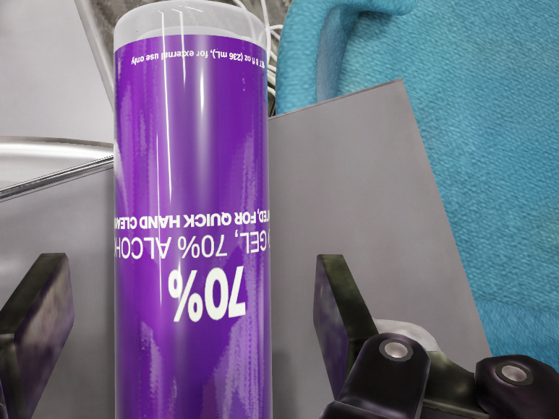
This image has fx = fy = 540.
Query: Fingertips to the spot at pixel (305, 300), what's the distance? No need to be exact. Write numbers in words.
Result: six centimetres
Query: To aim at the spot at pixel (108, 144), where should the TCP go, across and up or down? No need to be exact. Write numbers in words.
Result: five centimetres left / zero centimetres up
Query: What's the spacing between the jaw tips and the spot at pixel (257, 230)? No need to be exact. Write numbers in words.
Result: two centimetres
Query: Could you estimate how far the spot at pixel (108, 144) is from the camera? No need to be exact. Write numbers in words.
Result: twenty-six centimetres
